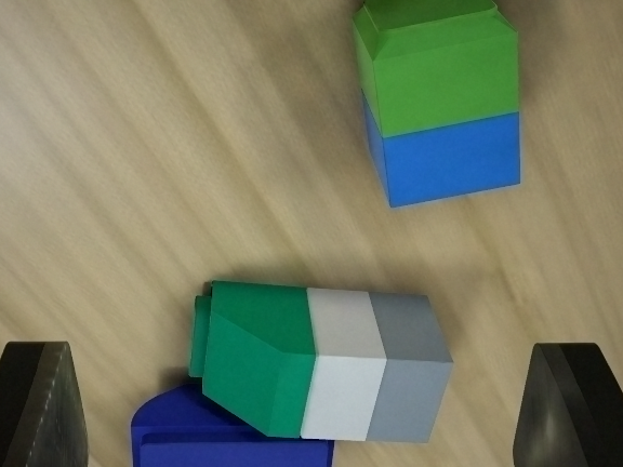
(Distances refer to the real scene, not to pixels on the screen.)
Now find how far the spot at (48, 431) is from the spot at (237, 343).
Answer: approximately 138 millimetres
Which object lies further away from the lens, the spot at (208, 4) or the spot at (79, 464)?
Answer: the spot at (208, 4)
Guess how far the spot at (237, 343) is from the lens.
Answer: approximately 227 millimetres
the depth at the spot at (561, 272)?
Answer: approximately 255 millimetres
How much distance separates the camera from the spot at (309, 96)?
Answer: approximately 214 millimetres
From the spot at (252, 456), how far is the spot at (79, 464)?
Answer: approximately 152 millimetres
